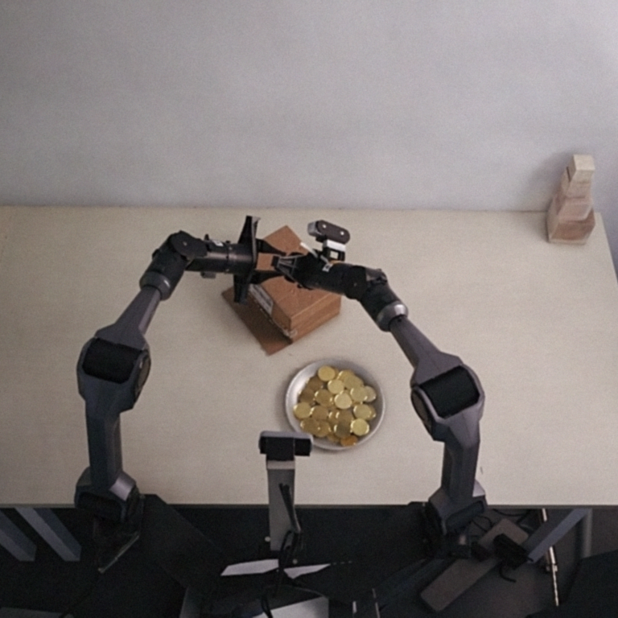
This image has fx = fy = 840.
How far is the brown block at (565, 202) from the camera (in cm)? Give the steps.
Physical size ≈ 9.0 cm
Edge pixels: (552, 199), (590, 208)
Apparent size = sqrt((590 - 552)^2 + (208 - 199)^2) = 39 px
Distance = focal length * physical size / apparent size = 840 * 9.0 / 39 = 193.8 cm
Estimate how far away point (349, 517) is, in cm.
234.9
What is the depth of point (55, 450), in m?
1.628
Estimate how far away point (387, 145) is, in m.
1.767
